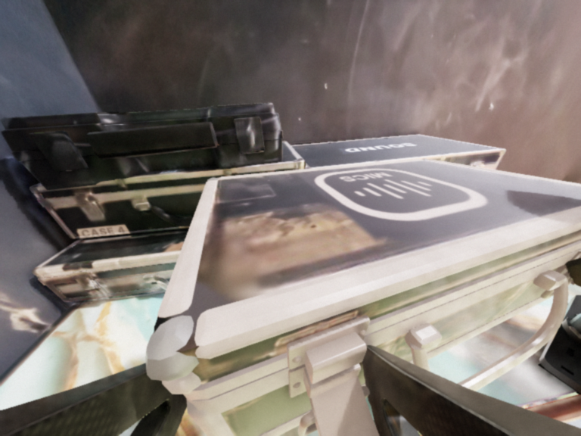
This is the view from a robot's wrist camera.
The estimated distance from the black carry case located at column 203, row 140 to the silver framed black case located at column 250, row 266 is twenty-eight centimetres.
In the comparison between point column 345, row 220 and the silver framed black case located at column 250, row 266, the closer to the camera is the silver framed black case located at column 250, row 266.
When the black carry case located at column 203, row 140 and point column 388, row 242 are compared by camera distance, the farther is the black carry case located at column 203, row 140.
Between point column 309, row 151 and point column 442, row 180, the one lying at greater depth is point column 309, row 151.
